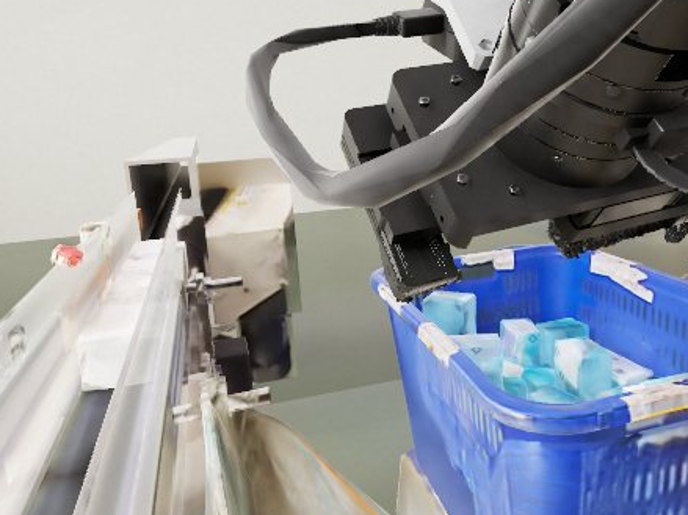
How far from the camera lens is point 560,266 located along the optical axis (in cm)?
133.8

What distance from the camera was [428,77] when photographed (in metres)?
0.199

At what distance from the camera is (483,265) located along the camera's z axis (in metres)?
1.321

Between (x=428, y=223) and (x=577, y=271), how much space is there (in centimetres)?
122.2

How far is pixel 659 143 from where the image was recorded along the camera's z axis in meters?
0.156

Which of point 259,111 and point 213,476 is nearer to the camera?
point 259,111

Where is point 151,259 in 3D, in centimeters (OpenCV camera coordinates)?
(-33.8, 0.1, 110.3)

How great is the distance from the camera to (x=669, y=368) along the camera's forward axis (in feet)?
3.426

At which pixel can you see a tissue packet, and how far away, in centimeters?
(522, 332), 123.3 centimeters

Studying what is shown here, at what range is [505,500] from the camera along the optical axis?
0.757 meters

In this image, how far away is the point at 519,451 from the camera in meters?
0.703

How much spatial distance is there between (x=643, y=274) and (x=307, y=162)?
3.708ft

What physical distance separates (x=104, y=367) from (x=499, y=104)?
706 mm

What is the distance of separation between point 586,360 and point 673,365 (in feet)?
0.520

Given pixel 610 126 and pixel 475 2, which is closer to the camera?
pixel 610 126

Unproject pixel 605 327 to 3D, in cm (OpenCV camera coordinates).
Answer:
(54.2, 14.6, 122.1)

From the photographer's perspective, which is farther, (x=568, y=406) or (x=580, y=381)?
(x=580, y=381)

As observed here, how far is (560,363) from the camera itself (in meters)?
1.101
